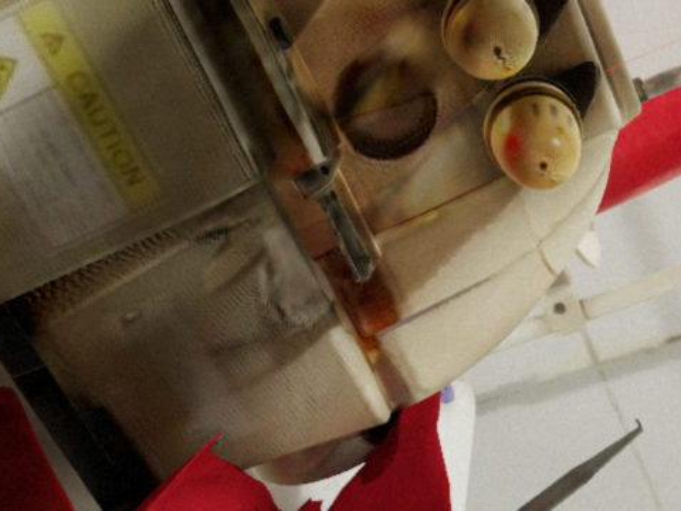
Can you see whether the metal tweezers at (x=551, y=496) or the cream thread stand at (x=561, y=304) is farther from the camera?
Looks like the cream thread stand.
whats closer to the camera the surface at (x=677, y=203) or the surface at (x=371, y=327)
The surface at (x=371, y=327) is the nearer one.
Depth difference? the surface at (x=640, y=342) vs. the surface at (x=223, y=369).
56.2 centimetres farther.
